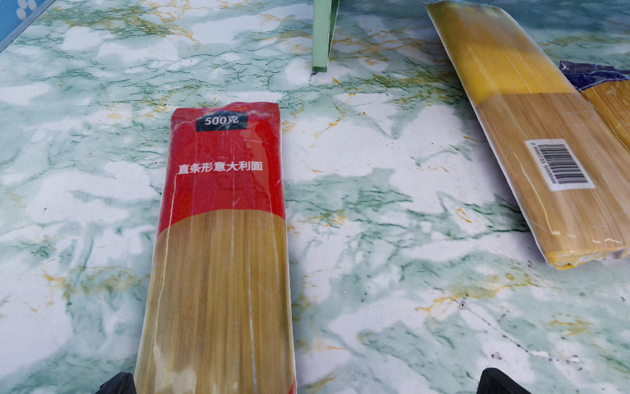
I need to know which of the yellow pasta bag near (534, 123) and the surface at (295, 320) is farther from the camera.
yellow pasta bag near (534, 123)
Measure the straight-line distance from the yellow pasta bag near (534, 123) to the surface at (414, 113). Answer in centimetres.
8.5
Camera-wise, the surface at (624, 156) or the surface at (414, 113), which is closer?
surface at (624, 156)
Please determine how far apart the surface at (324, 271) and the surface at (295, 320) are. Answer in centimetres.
3.5
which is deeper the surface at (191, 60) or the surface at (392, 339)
surface at (191, 60)
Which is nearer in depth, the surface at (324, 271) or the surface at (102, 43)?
surface at (324, 271)
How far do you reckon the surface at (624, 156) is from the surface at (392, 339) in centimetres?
18.7
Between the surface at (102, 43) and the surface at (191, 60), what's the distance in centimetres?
10.2
